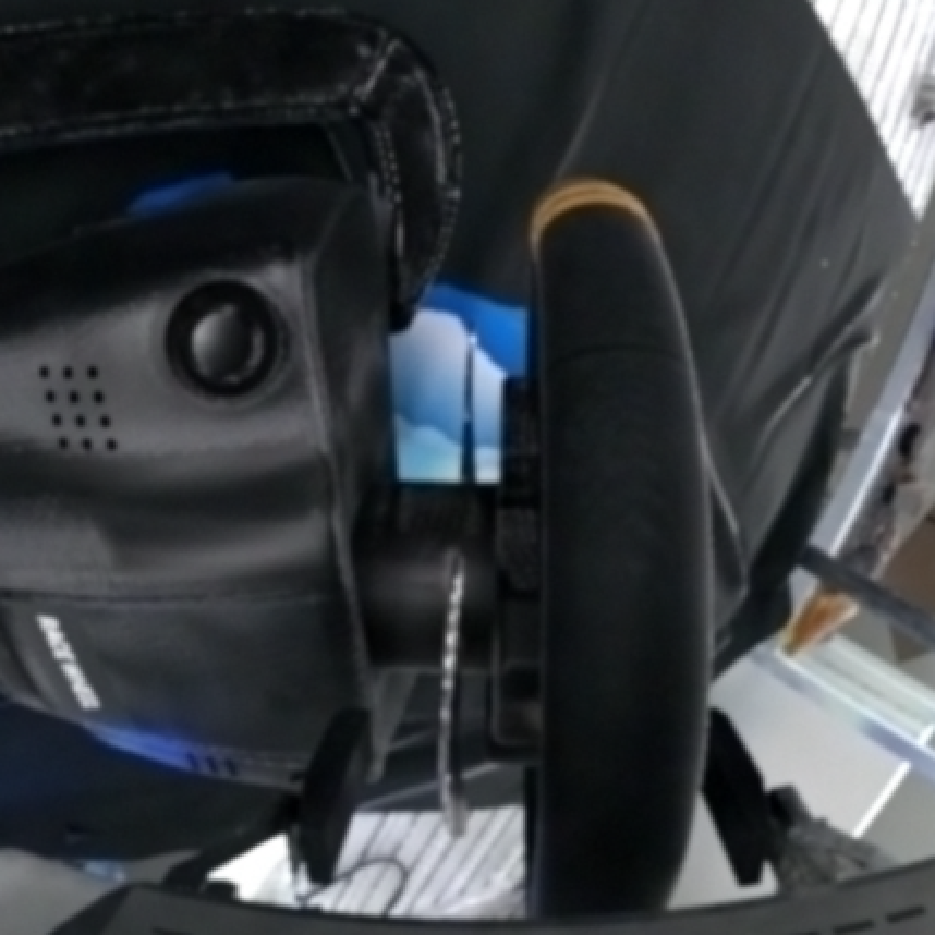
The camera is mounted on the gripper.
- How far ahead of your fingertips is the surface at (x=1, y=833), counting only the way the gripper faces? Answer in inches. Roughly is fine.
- 4in.
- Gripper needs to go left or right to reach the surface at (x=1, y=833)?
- Left.
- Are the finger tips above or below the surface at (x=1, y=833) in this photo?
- Above.
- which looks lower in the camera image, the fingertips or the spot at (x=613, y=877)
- The spot at (x=613, y=877).
